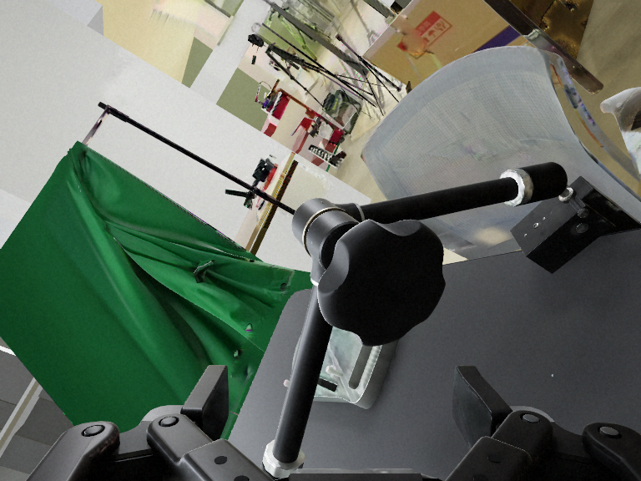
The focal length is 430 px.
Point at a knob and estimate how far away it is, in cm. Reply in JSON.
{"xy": [371, 281], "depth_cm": 21.5}
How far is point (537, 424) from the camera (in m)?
0.119
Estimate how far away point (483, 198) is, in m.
0.342
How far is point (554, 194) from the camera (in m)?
0.365
